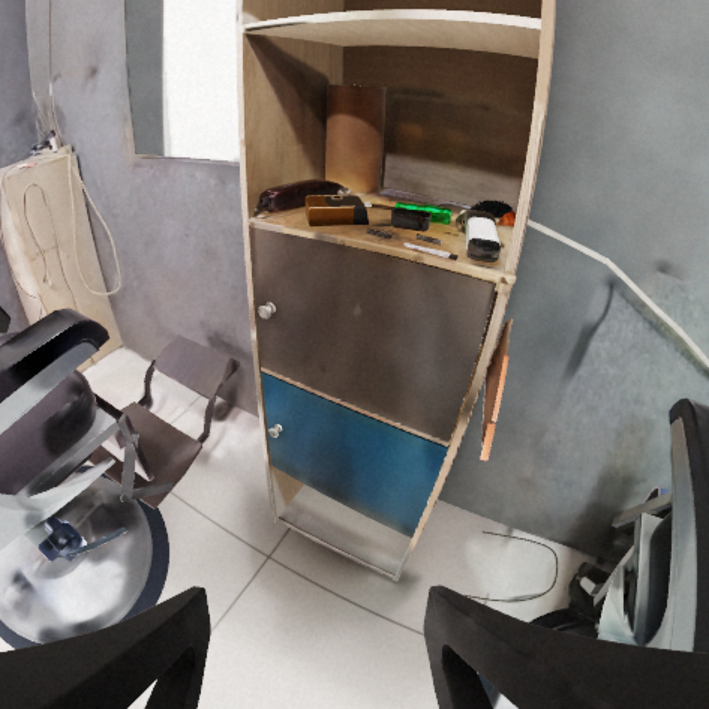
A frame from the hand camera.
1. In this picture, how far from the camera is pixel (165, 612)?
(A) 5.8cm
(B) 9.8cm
A
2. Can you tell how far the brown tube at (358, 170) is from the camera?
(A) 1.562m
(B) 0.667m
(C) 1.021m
B
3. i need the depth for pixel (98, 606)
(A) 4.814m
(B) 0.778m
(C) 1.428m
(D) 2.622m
B
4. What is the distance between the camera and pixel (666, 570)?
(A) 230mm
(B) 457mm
B
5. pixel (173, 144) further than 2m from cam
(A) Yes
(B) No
B
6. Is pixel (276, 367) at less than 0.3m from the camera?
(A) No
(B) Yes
A
